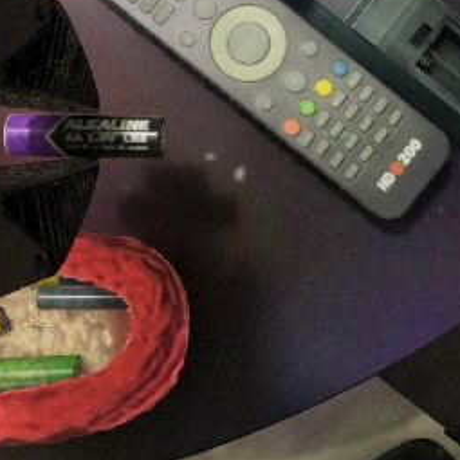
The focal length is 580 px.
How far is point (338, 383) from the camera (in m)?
0.28
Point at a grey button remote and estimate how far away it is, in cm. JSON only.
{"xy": [343, 119], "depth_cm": 25.5}
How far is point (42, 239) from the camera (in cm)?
14.7
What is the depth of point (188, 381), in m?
0.28
